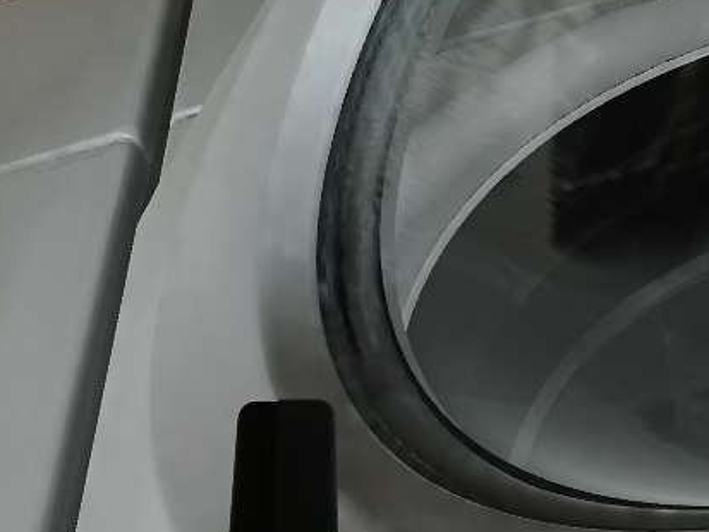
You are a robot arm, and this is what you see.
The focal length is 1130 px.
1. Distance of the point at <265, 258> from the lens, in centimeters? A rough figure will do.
38
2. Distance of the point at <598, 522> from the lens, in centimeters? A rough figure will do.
22
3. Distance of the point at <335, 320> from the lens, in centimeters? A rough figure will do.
36
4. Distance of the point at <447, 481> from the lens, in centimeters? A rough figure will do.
26
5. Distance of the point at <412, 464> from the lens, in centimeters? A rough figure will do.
28
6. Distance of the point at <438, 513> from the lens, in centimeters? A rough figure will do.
24
